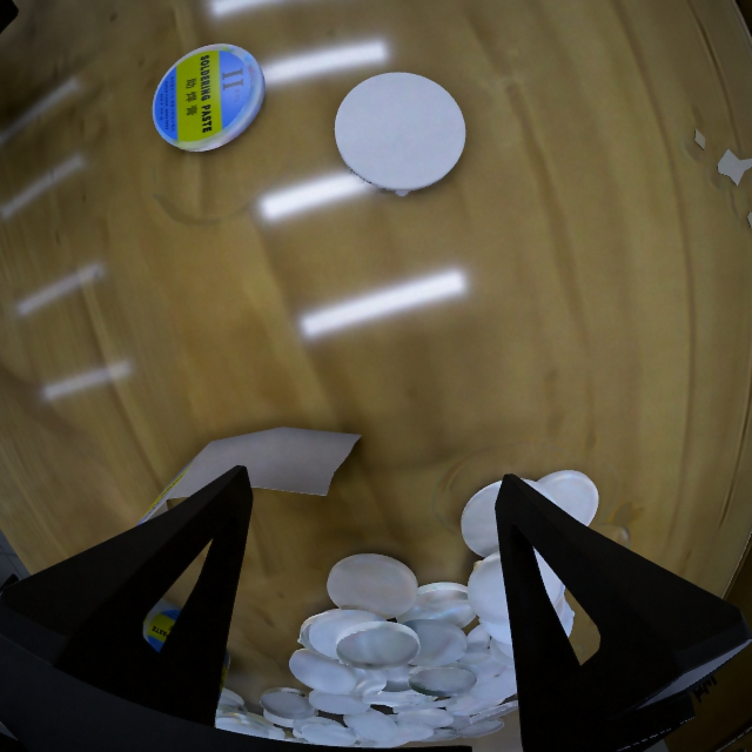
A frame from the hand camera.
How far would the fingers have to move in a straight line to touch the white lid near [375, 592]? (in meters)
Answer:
0.138 metres
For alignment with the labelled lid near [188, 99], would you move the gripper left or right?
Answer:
left
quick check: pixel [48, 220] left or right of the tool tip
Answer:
left
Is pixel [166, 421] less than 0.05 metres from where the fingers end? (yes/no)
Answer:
no
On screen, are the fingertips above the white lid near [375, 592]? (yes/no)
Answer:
yes
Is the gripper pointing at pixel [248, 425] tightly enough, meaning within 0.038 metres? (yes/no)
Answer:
no
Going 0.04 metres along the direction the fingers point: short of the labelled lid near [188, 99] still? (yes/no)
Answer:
yes
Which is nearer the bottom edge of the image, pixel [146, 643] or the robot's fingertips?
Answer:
pixel [146, 643]
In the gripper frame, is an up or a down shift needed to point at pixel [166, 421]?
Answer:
down
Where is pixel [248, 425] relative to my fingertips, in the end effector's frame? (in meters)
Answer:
left by 0.063 metres, then down by 0.029 metres, then forward by 0.069 metres
